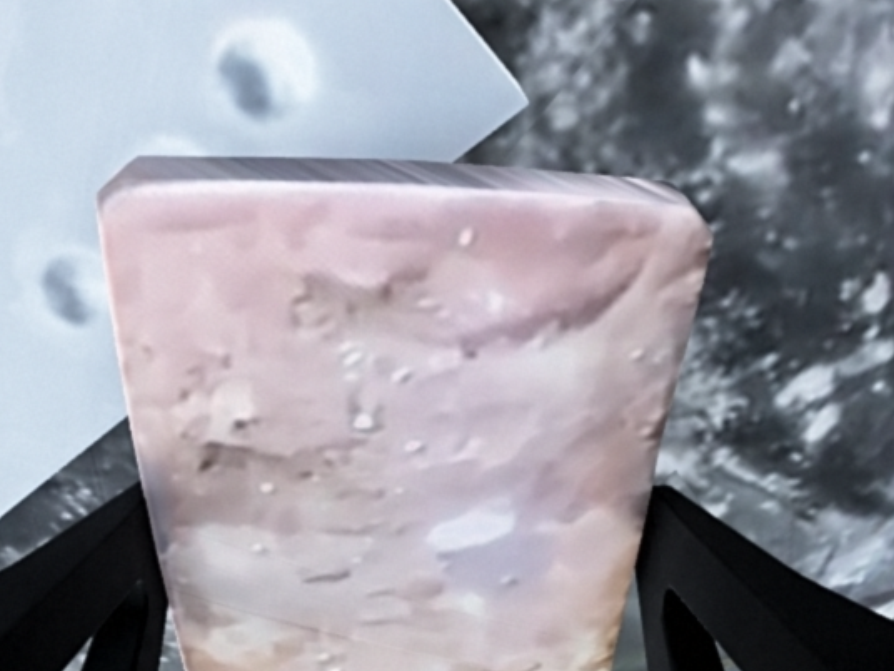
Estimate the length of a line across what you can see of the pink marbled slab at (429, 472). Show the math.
Actual span ≈ 6.4 cm
Edges: (136, 457), (652, 484)
Apparent span = √((652 - 136)² + (484 - 457)²) = 517 px
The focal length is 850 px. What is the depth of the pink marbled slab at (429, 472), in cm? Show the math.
Distance from the camera = focal length · actual span / apparent span = 850 · 6.4 / 517 = 10.5 cm
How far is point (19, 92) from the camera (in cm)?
11.4
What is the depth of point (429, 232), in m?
0.087
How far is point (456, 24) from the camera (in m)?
0.111
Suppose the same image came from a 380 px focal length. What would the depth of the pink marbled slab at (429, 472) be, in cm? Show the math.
Distance from the camera = focal length · actual span / apparent span = 380 · 6.4 / 517 = 4.7 cm
